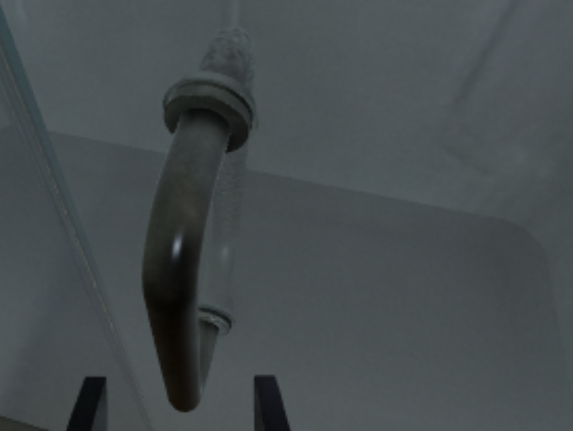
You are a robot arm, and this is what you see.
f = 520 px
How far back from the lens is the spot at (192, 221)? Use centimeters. Maybe 15.8 centimeters.
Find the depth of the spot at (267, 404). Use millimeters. About 169 millimeters from the camera.
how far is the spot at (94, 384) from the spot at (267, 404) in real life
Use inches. It's about 2.2 inches.
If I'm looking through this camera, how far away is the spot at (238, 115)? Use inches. I'd say 6.8 inches.
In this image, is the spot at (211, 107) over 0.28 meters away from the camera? No.
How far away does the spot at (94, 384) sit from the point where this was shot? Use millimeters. 169 millimeters.
